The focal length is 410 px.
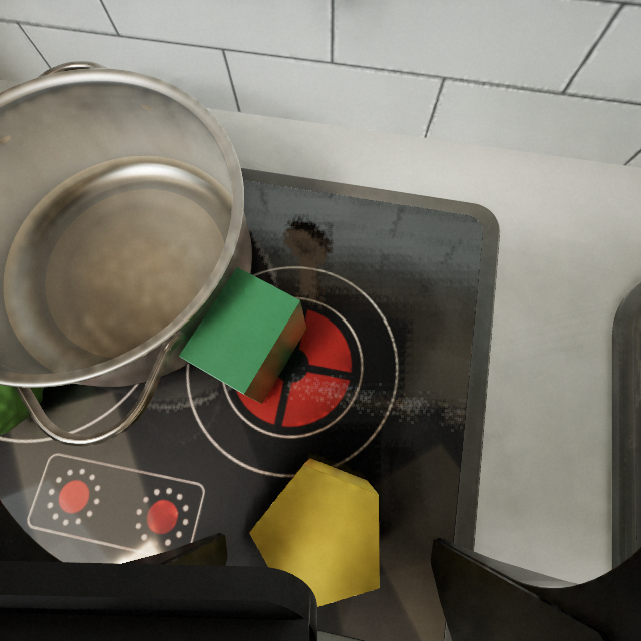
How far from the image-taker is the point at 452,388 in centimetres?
17.1

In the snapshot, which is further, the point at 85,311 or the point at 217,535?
the point at 85,311

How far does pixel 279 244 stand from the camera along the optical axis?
0.629 feet

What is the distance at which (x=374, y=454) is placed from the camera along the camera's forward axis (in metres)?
0.17

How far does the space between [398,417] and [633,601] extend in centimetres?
11.5

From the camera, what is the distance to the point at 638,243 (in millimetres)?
191

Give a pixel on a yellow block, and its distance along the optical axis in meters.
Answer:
[345,531], 0.121 meters

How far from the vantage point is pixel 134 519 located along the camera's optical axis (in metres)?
0.16

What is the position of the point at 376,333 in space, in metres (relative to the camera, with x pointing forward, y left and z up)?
(0.179, -0.024, -0.005)

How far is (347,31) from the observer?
0.16 m

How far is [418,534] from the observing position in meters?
0.16

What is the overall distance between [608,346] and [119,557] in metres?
0.22

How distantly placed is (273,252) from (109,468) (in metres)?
0.12

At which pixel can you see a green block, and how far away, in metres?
(245,322), 0.142 metres

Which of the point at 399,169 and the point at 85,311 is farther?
the point at 399,169

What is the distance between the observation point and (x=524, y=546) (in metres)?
0.16

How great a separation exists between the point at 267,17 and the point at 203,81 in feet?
0.17

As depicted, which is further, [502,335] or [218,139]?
[502,335]

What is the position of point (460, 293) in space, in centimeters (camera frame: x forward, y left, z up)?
(18.3, -6.3, 1.2)
